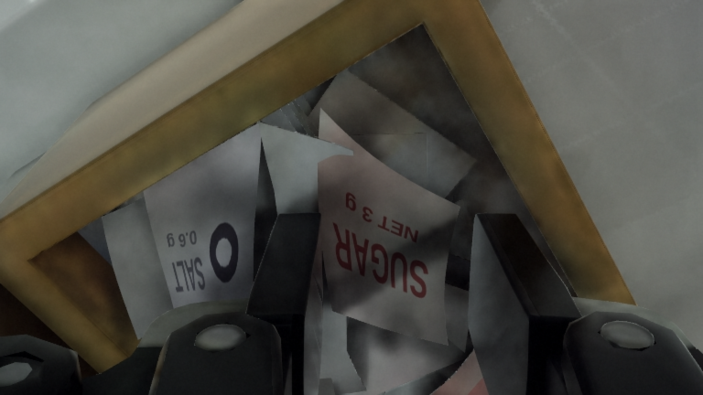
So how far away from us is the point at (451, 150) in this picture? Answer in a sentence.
In this image, the depth of the point at (451, 150) is roughly 12.2 centimeters.
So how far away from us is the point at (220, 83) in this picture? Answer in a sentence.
In this image, the depth of the point at (220, 83) is roughly 9.3 centimeters.
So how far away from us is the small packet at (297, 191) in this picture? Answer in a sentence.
In this image, the depth of the small packet at (297, 191) is roughly 10.7 centimeters.
